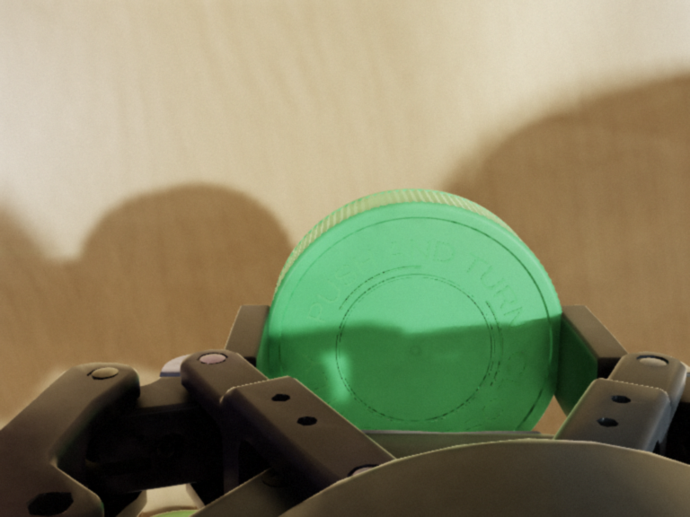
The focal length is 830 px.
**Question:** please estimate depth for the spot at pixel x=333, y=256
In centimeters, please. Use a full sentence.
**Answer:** The camera is separated from the spot at pixel x=333, y=256 by 18.5 cm.

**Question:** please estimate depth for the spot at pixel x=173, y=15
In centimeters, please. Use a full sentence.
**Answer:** The camera is separated from the spot at pixel x=173, y=15 by 29.4 cm.

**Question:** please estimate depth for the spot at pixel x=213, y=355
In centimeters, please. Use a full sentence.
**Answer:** The camera is separated from the spot at pixel x=213, y=355 by 15.2 cm.

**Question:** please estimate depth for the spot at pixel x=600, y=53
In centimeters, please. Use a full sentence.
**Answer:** The camera is separated from the spot at pixel x=600, y=53 by 29.5 cm.

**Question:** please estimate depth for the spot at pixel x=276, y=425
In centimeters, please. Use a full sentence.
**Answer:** The camera is separated from the spot at pixel x=276, y=425 by 11.6 cm.

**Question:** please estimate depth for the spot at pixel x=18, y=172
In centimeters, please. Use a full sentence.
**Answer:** The camera is separated from the spot at pixel x=18, y=172 by 30.9 cm.

